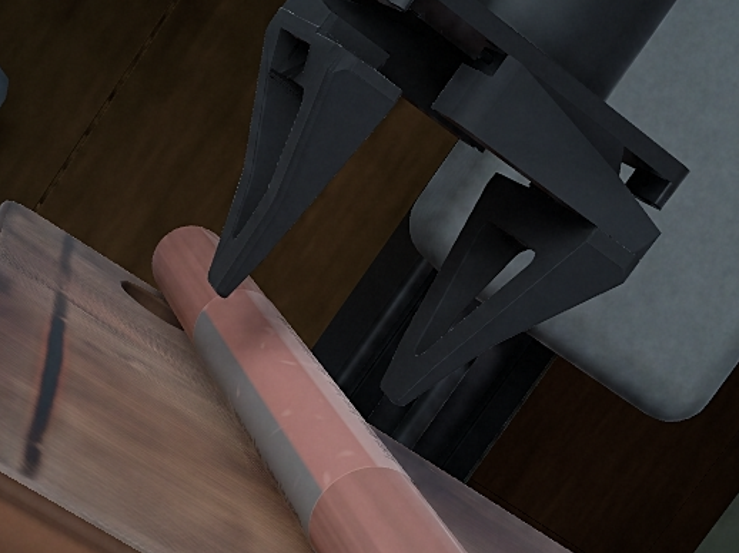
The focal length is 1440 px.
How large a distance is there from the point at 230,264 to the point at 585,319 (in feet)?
1.11

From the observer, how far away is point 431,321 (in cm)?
42.8

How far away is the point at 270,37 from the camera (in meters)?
0.41

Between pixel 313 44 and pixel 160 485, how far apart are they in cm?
12.0

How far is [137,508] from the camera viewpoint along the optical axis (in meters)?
0.30

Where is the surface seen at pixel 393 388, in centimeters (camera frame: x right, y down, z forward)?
(0.7, 3.3, 42.3)

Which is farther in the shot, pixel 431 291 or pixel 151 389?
pixel 431 291

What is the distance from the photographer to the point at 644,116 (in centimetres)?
68.0

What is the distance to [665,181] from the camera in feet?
1.30

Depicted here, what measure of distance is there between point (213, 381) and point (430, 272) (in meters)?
0.37

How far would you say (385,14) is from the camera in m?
0.42

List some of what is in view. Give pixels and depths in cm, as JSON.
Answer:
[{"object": "pink rolling pin", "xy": [377, 545], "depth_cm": 31.6}]

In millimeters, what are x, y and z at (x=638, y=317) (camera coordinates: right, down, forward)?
(129, 20, 699)

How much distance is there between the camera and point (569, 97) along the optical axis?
1.236 ft

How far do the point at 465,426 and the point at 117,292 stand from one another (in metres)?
0.38

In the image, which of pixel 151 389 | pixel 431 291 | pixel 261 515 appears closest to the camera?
pixel 261 515

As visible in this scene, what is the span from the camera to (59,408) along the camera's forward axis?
32.8 cm
